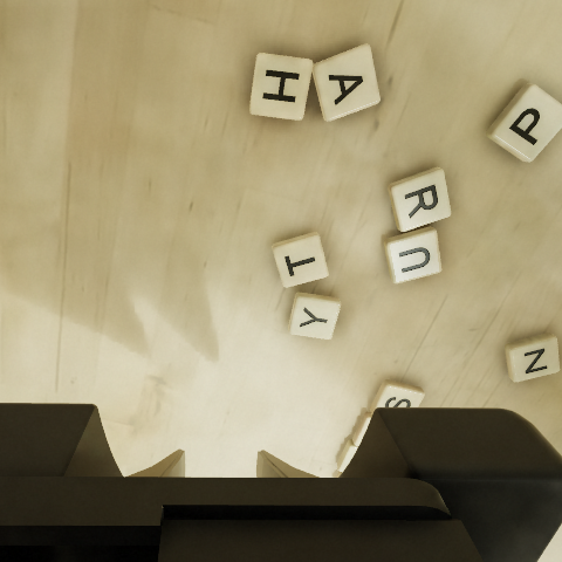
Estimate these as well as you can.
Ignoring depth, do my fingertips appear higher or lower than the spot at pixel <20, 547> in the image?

higher

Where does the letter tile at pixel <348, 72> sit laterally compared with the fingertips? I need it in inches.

1.7 in to the right

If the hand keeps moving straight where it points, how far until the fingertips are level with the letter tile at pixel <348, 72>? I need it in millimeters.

43 mm

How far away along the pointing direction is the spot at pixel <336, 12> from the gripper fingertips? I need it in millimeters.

49 mm

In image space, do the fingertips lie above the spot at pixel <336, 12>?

no

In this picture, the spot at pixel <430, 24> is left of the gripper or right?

right

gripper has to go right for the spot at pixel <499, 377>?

yes

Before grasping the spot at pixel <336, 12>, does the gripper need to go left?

no

